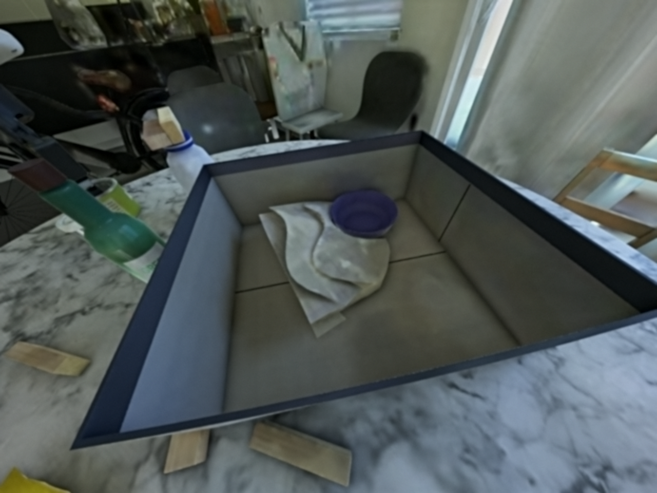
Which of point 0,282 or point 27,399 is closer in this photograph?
point 27,399

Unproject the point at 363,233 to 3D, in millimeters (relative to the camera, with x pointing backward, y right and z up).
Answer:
(-255, 46, 17)

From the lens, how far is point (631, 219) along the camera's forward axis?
2.142 feet

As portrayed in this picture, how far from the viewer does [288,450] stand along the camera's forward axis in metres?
0.142

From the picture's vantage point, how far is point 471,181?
20.4 cm

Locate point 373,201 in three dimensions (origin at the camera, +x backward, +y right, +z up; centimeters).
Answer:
(-31.7, 7.4, 7.4)

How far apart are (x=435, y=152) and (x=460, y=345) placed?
0.225 meters

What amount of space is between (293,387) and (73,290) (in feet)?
1.169

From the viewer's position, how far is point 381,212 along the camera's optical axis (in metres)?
0.311

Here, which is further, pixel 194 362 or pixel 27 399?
pixel 27 399

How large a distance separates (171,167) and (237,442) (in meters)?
0.339

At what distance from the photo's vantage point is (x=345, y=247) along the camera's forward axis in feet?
0.760

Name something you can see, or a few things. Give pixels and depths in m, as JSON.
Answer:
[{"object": "chair", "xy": [388, 97], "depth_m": 1.246}, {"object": "purple bowl", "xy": [350, 217], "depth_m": 0.320}, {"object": "green bottle", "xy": [118, 235], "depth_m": 0.187}, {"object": "wavy white sheet", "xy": [296, 239], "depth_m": 0.223}, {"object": "wooden block", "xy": [48, 356], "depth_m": 0.199}, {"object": "open box", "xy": [546, 279], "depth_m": 0.156}]

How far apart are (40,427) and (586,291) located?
471mm

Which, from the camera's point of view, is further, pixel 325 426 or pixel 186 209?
pixel 186 209

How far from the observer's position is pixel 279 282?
25.6 centimetres

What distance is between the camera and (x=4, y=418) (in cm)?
18.9

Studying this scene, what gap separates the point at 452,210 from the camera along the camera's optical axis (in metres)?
0.237
